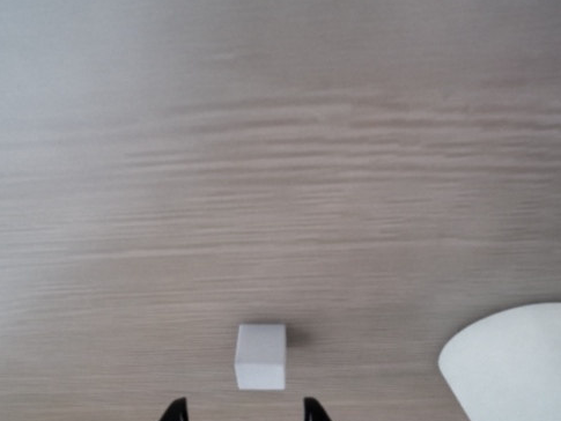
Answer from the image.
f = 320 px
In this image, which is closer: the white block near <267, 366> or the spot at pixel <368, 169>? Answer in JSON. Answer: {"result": "spot at pixel <368, 169>"}
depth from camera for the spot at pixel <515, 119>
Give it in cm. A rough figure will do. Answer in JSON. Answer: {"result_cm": 9}
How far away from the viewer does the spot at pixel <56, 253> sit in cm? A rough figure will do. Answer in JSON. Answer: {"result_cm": 12}
